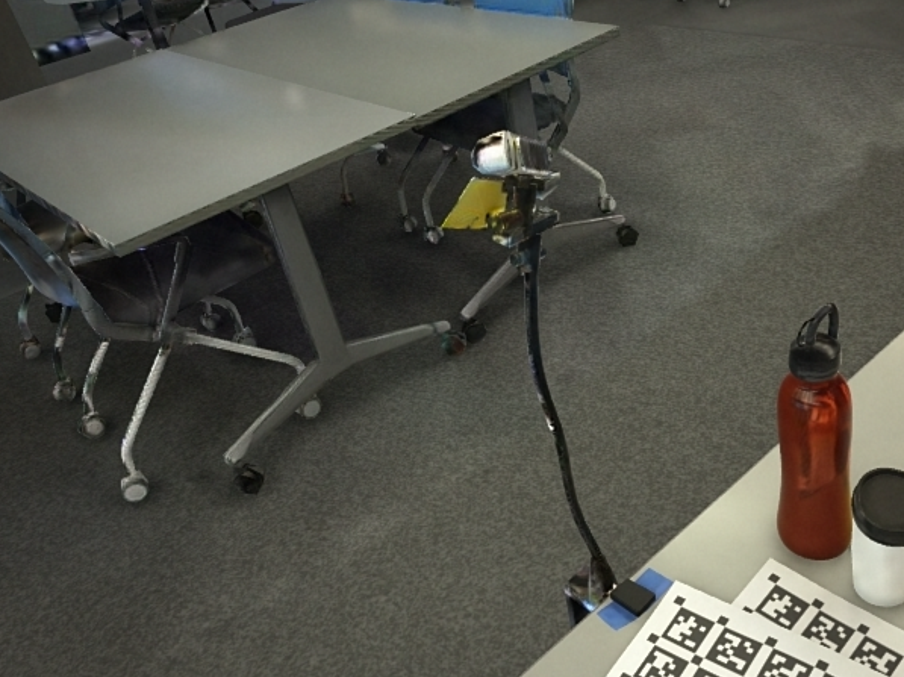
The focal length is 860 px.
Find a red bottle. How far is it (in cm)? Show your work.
Pixel: (829, 521)
Edge pixels: (781, 466), (849, 466)
Span in pixels = 849 - 781 = 68 px
Physical span ≈ 6.1 cm
Distance = focal length * physical span / span in pixels = 860 * 6.1 / 68 = 77.1 cm
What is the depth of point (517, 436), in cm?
220.1
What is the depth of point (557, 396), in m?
2.318
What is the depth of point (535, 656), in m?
1.657
